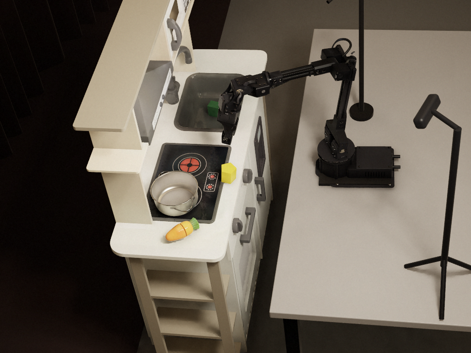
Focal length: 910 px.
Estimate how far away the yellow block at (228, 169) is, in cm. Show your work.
Physical size ≈ 5.4 cm
Edge pixels: (228, 162), (228, 183)
Size in pixels = 183 - 162 = 21 px
Depth = focal length · physical size / size in pixels = 910 · 5.4 / 21 = 234.0 cm
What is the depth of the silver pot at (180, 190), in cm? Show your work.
Physical size ≈ 11.8 cm
Edge pixels: (150, 193), (197, 193)
Size in pixels = 197 - 150 = 47 px
Depth = focal length · physical size / size in pixels = 910 · 11.8 / 47 = 228.5 cm
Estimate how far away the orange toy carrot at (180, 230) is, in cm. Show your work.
Physical size ≈ 8.8 cm
Edge pixels: (166, 238), (198, 222)
Size in pixels = √((198 - 166)² + (238 - 222)²) = 36 px
Depth = focal length · physical size / size in pixels = 910 · 8.8 / 36 = 222.4 cm
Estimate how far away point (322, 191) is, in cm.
245.9
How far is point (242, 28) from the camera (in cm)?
371.8
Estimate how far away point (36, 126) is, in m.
3.42
